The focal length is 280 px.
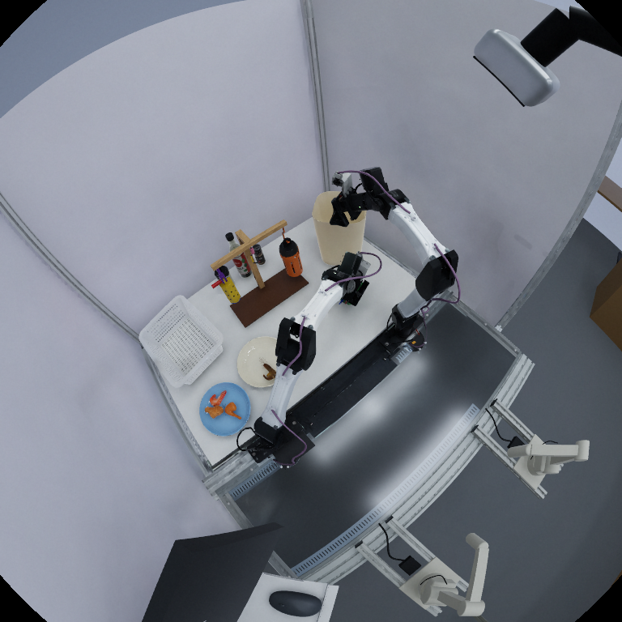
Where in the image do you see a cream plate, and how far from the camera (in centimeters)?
(257, 347), 106.7 centimeters

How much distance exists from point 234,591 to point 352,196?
96.5cm

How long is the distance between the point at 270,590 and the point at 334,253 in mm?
1149

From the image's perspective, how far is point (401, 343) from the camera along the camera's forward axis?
1006 mm

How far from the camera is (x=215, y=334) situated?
102.5cm

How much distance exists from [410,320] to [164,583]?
97.7 cm

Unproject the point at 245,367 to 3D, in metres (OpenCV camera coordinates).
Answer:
(-0.246, 0.213, 1.028)

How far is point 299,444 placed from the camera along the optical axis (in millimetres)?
859

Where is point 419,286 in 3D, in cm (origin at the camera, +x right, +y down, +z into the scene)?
(28.5, -6.5, 69.7)

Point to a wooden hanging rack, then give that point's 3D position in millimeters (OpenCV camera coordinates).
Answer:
(279, 291), at (-133, -84, 1190)

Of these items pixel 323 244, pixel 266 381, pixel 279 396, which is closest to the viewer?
pixel 279 396

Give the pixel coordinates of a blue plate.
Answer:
(229, 426)

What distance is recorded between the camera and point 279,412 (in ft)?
2.45

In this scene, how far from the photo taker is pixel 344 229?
40.35 inches

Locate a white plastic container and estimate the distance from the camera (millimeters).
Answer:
(185, 308), 1151 millimeters

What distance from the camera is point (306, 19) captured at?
63.4cm

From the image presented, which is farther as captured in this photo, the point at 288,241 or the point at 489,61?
the point at 288,241

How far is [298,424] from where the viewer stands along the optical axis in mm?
885

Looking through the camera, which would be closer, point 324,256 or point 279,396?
point 279,396

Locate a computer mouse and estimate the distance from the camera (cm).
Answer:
(291,605), 32.4 cm

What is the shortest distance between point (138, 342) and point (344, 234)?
3.499ft

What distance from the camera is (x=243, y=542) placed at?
0.25 m
